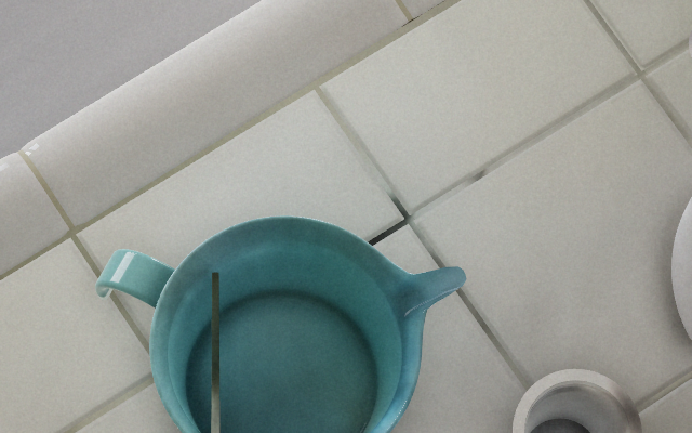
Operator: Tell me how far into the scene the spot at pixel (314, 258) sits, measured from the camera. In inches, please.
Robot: 36.5 in.
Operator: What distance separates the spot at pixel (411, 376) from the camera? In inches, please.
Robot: 35.2 in.
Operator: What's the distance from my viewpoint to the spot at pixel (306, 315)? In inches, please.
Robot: 37.7 in.
